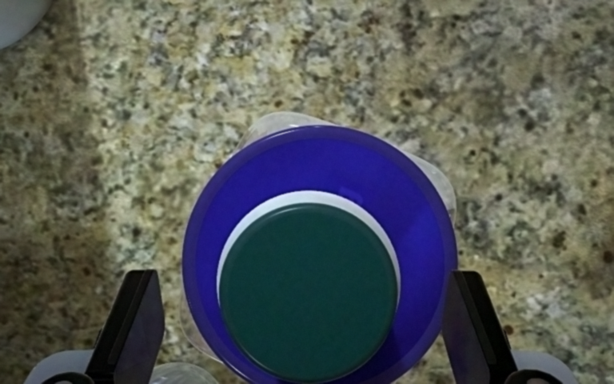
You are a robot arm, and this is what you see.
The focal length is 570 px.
<question>Please report the distance between the lens and point (28, 331).</question>
<answer>40.1 centimetres</answer>
<question>What is the depth value of point (530, 377)?</question>
<answer>10.8 centimetres</answer>
<question>Let me know the depth of point (316, 227).</question>
<answer>12.7 centimetres</answer>
<question>Tell me the distance from the camera to point (462, 35).</question>
<answer>41.6 centimetres</answer>
